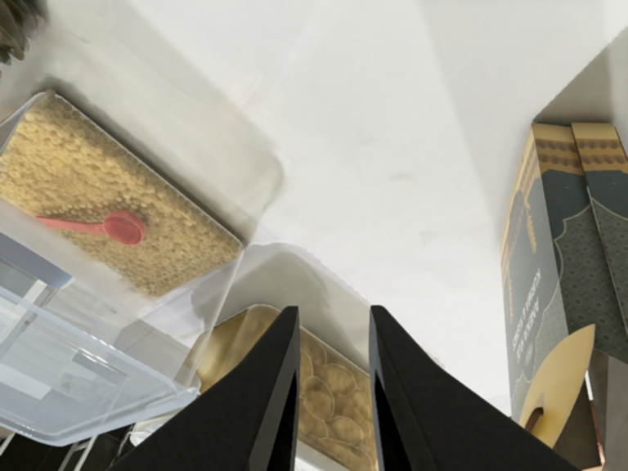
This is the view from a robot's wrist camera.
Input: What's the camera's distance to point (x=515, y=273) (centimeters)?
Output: 29.5
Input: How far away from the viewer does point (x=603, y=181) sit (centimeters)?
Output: 24.9
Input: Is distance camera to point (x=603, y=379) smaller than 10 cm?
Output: no
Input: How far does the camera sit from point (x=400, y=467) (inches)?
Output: 3.7
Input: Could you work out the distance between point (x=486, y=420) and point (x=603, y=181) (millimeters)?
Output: 230
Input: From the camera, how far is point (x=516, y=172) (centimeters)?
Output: 32.1
